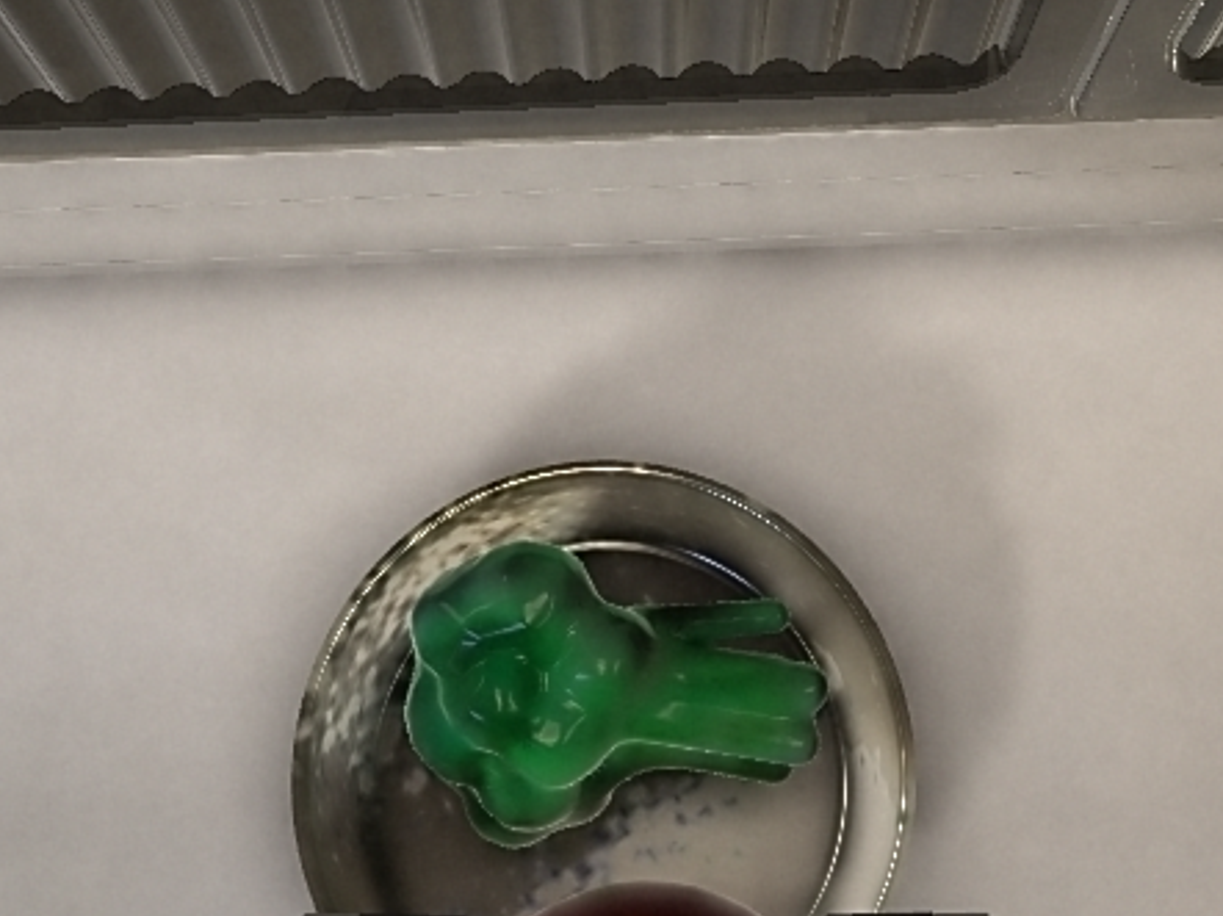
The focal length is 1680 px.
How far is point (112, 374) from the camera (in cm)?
30.5
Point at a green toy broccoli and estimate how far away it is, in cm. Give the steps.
Position in the image: (499, 673)
Endpoints: (406, 721), (785, 626)
Size in pixels = sqrt((785 - 406)^2 + (721 - 626)^2) = 391 px
Physical size: about 5.7 cm
Distance = focal length * physical size / size in pixels = 1680 * 5.7 / 391 = 24.5 cm
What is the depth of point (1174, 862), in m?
0.274
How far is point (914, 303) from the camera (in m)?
0.307
